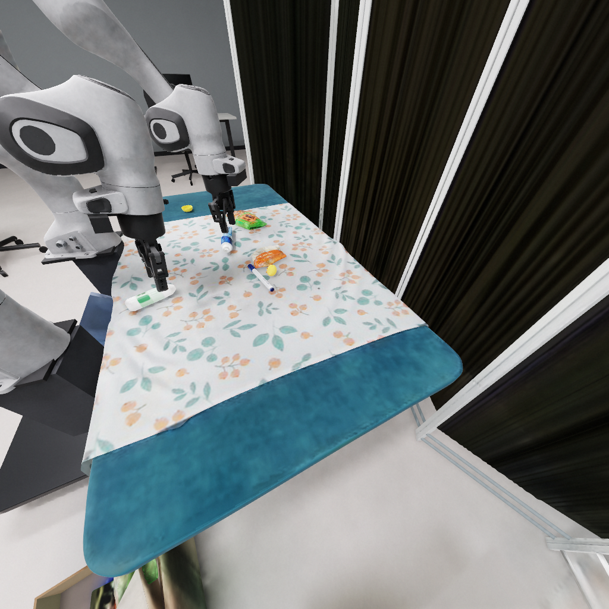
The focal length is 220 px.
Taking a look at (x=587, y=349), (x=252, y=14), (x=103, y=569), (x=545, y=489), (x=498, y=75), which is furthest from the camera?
(x=252, y=14)

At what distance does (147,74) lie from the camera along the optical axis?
0.560 metres

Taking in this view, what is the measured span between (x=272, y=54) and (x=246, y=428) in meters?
1.589

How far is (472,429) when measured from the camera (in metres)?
0.733

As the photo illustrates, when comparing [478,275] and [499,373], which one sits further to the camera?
[478,275]

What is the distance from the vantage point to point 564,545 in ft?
2.325

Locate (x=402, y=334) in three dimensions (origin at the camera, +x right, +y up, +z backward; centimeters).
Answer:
(23.9, -7.3, -54.3)

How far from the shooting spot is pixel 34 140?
29.7 cm

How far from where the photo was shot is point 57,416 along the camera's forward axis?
1.817 ft

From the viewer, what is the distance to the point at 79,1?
424mm

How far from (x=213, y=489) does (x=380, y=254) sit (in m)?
1.087

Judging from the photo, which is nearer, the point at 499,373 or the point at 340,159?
the point at 499,373

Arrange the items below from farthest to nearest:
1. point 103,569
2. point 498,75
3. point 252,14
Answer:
point 252,14, point 498,75, point 103,569

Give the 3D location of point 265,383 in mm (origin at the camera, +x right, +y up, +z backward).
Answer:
(-79, -161, -451)

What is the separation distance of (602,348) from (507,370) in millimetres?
165

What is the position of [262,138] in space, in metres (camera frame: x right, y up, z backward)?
(-0.241, 0.954, -1.275)

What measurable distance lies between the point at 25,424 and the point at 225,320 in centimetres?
108.2

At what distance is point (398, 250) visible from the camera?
1.022 meters

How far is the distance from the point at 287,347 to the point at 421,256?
71.6 cm

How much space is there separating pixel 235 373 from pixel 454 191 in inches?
33.30

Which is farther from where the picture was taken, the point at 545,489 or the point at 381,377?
the point at 545,489

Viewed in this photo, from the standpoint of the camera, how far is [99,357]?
601 millimetres

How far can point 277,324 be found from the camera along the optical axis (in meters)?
0.560
